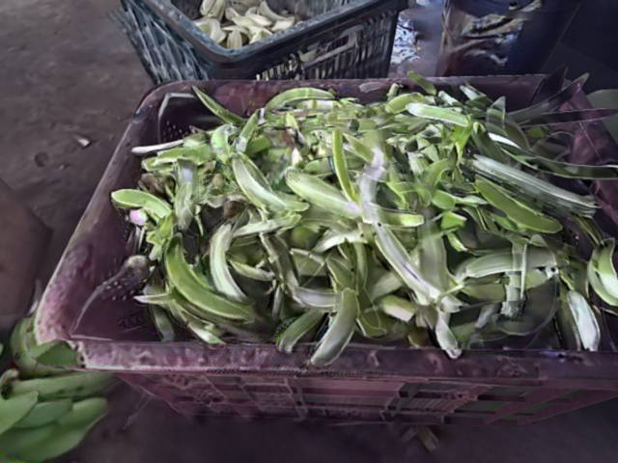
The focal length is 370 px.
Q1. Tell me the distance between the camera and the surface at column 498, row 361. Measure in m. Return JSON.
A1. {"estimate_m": 0.26}

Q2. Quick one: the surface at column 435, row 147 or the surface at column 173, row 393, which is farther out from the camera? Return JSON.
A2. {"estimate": "surface at column 173, row 393"}

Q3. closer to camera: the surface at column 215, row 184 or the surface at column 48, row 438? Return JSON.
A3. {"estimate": "surface at column 215, row 184"}

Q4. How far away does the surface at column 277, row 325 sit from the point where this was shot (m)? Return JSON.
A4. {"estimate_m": 0.31}

